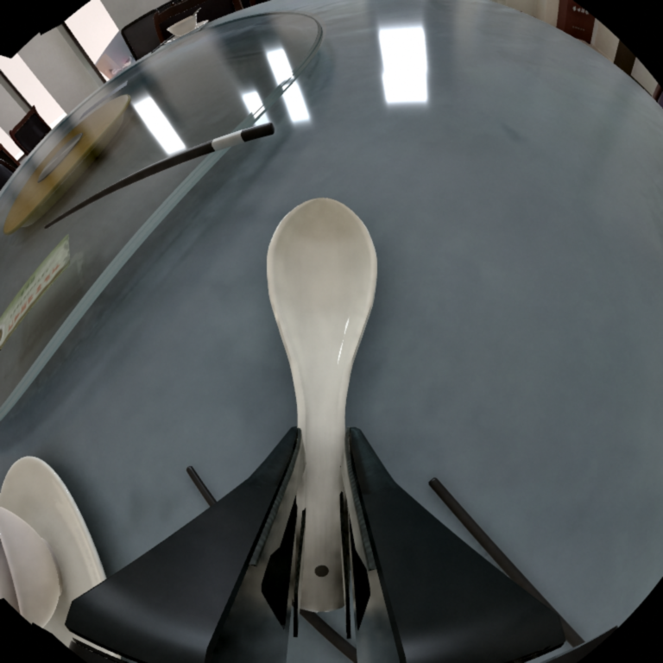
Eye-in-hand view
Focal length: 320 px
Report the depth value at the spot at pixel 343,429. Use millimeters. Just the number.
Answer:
95
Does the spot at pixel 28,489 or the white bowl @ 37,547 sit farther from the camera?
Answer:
spot at pixel 28,489
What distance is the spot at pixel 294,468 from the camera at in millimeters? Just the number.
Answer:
70
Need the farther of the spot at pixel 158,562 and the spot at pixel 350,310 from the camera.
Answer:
spot at pixel 350,310
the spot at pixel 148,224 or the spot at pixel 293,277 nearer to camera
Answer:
spot at pixel 293,277
